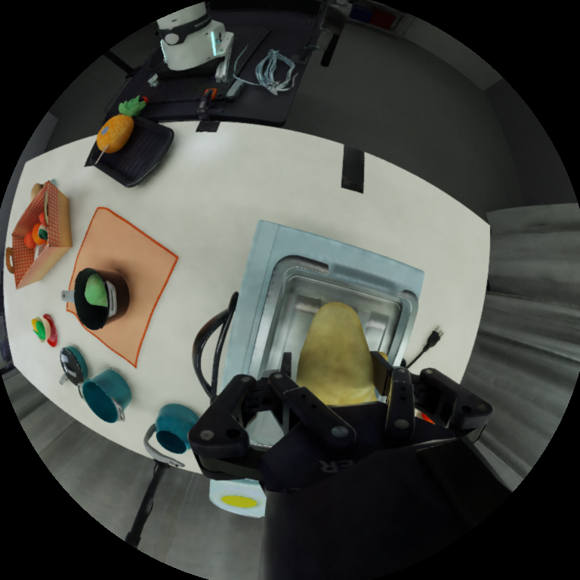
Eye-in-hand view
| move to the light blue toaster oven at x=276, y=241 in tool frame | left by 4 centimetres, up by 10 centimetres and forward by 1 centimetre |
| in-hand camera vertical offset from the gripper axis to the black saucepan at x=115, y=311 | up by 1 centimetre |
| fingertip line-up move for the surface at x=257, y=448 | left by 7 centimetres and down by 13 centimetres |
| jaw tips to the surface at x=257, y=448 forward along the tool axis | 1 centimetre |
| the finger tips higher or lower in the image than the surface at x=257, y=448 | higher |
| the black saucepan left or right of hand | left |
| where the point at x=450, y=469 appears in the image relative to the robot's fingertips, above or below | below |
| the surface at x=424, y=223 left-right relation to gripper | right |
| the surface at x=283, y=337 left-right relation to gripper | left |
